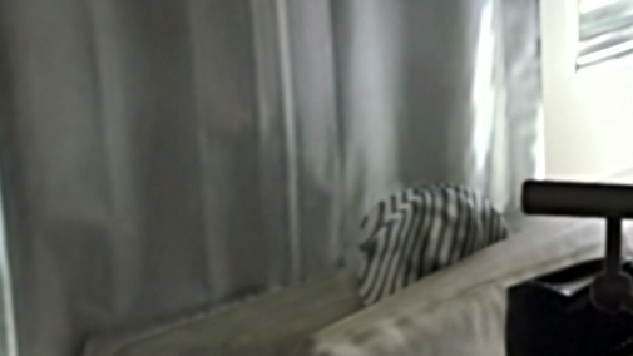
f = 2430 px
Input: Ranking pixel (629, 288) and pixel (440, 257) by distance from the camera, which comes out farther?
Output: Pixel (440, 257)
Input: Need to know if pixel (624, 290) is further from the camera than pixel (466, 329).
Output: Nope
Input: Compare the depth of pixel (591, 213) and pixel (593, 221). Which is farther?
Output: Pixel (593, 221)
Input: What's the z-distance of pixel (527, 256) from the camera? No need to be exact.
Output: 11 ft
